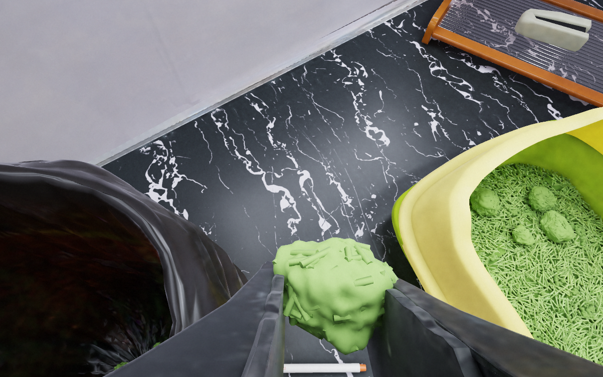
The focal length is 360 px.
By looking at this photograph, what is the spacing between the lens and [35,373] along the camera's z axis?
0.34 metres

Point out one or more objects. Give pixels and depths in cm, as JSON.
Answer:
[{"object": "stapler", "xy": [572, 35], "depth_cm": 53.7}, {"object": "white pen", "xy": [348, 367], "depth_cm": 40.2}]

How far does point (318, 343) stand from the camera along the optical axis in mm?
421

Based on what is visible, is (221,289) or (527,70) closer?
(221,289)

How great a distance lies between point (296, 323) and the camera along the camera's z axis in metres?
0.08

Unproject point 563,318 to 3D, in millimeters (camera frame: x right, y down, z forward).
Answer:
(294, 146, 406)

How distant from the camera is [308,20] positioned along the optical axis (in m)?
0.56

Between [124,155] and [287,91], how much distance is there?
26.4cm

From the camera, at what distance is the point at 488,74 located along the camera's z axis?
569 millimetres

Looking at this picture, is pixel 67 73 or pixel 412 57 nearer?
pixel 67 73

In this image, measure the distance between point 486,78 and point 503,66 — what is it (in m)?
0.03

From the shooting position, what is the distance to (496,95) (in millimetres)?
553

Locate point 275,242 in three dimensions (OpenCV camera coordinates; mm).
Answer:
(-34, 71, 469)

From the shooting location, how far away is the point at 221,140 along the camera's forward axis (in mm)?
531

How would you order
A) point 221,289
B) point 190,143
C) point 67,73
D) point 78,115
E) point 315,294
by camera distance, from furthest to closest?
point 190,143
point 78,115
point 67,73
point 221,289
point 315,294

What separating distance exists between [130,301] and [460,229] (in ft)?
1.15

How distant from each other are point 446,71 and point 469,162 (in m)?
0.27

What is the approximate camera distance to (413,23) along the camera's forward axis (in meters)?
0.61
